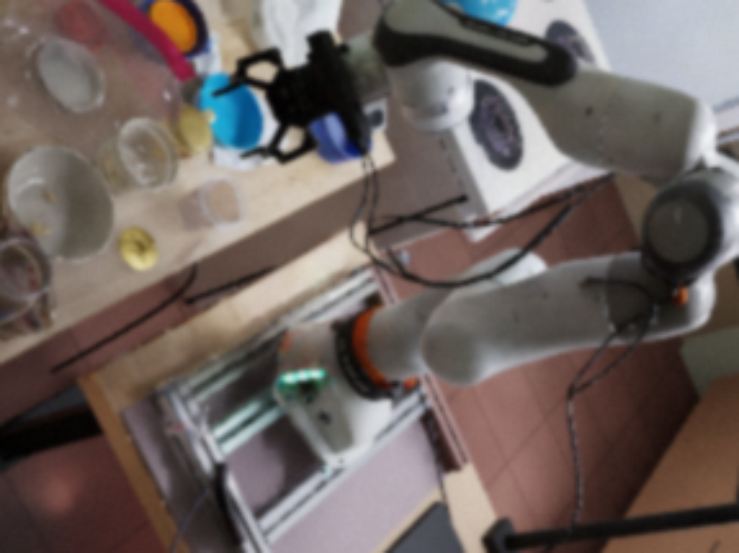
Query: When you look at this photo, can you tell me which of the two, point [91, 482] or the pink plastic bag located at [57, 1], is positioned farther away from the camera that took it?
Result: point [91, 482]
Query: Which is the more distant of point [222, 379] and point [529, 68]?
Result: point [222, 379]
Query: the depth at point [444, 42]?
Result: 1.29 meters
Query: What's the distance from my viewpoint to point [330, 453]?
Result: 1.62 meters
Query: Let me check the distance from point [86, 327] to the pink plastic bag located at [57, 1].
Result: 1.18 meters
